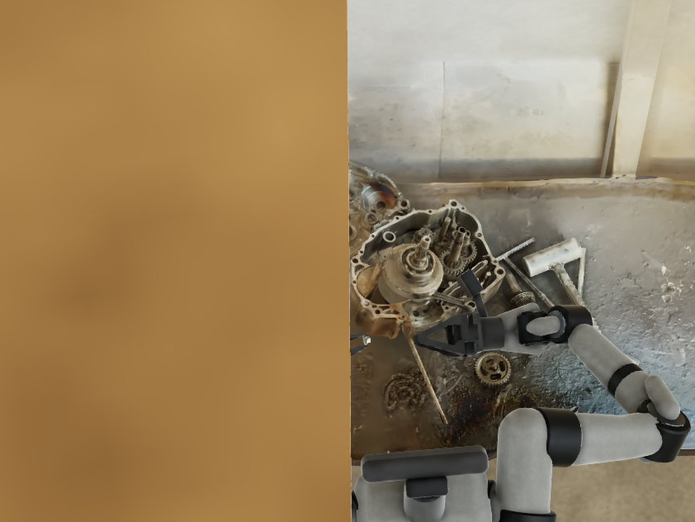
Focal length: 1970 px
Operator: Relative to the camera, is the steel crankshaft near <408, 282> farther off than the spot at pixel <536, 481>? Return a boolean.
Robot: true
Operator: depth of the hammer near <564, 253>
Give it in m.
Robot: around 3.59 m
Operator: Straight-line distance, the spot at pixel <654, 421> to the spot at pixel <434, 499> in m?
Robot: around 0.43 m
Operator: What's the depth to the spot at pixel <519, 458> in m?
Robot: around 2.91 m
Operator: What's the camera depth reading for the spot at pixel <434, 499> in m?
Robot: around 2.82 m
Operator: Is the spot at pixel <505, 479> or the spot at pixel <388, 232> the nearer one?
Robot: the spot at pixel <505, 479>
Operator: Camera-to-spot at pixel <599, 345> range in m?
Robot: around 3.22 m
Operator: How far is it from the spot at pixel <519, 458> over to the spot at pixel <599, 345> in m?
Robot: around 0.38 m
